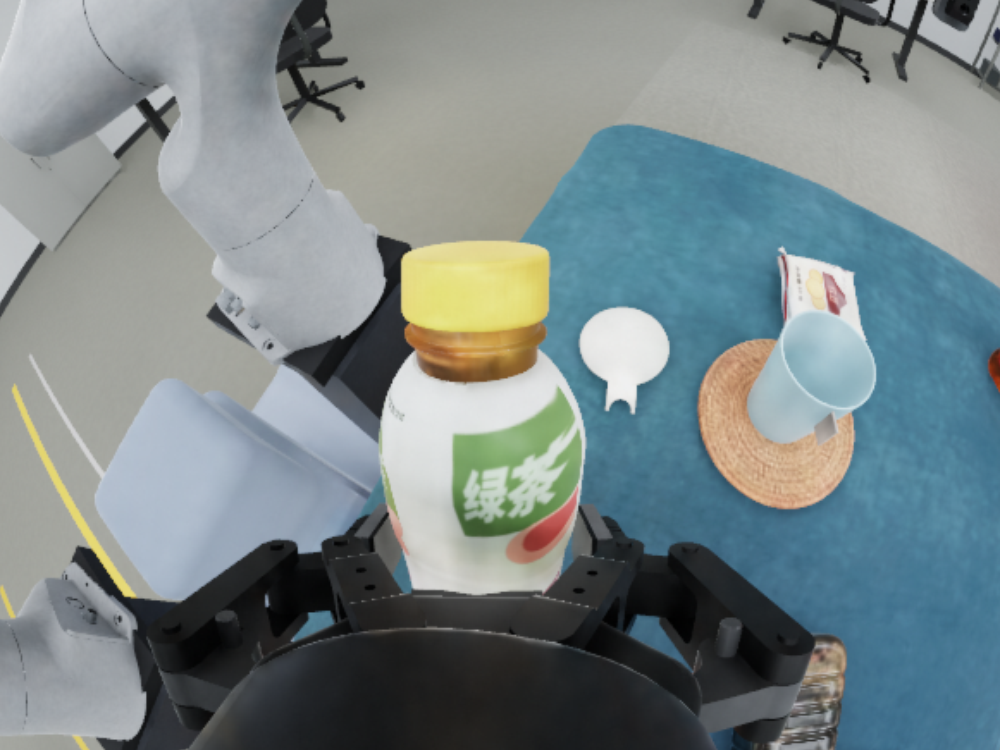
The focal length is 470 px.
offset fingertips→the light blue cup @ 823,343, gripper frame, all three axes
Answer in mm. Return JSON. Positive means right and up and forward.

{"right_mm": 254, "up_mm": 82, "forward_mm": 144}

